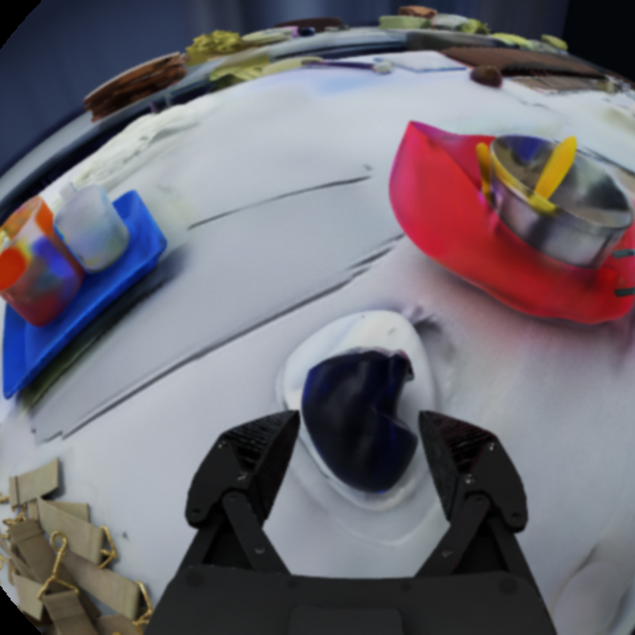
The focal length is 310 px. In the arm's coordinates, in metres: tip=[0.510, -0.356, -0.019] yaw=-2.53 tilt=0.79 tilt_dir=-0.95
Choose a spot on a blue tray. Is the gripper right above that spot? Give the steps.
Blue tray: pixel (102, 289)
Going straight down, the gripper lands at: (360, 419)
Error right in the image ≈ -0.321 m
Error up in the image ≈ 0.137 m
Image right, in the arm's axes = (cos(yaw), sin(yaw)) = (cos(-2.53), sin(-2.53)) = (-0.819, -0.574)
Image up, in the arm's axes = (-sin(yaw), cos(yaw)) = (0.574, -0.819)
Move = error right × image right + error up × image up = -0.321 × (-0.819, -0.574) + 0.137 × (0.574, -0.819) = (0.342, 0.072) m
New position = tip + move = (0.510, -0.356) + (0.342, 0.072) = (0.852, -0.284) m
Distance to move = √(0.342² + 0.072²) = 0.349 m
Lined up (within 0.02 m)? 0.349 ≥ 0.02, so no
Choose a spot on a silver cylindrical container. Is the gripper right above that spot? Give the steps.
Silver cylindrical container: pixel (570, 234)
Going straight down, the gripper lands at: (360, 419)
Error right in the image ≈ 0.153 m
Error up in the image ≈ 0.100 m
Image right, in the arm's axes = (cos(yaw), sin(yaw)) = (cos(-2.53), sin(-2.53)) = (-0.819, -0.574)
Image up, in the arm's axes = (-sin(yaw), cos(yaw)) = (0.574, -0.819)
Move = error right × image right + error up × image up = 0.153 × (-0.819, -0.574) + 0.100 × (0.574, -0.819) = (-0.068, -0.170) m
New position = tip + move = (0.510, -0.356) + (-0.068, -0.170) = (0.442, -0.526) m
Distance to move = √((-0.068)² + (-0.170)²) = 0.183 m
Lined up (within 0.02 m)? 0.183 ≥ 0.02, so no
